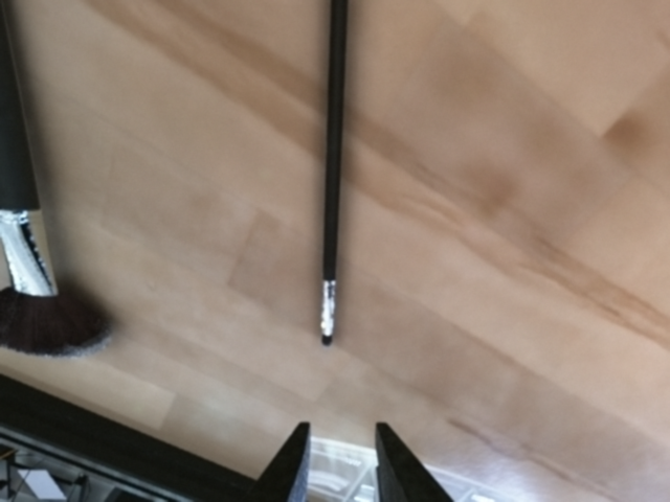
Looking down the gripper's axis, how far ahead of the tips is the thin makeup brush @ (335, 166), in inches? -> 0.5 inches
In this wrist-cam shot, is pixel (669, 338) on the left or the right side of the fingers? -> right
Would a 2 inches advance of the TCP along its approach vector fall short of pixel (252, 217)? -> no
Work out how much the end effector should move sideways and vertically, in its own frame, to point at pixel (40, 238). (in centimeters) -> left 13.1 centimeters, up 6.8 centimeters
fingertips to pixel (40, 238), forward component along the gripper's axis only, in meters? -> 0.024 meters
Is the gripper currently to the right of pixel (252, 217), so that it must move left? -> yes
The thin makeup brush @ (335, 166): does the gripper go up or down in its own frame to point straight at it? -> up
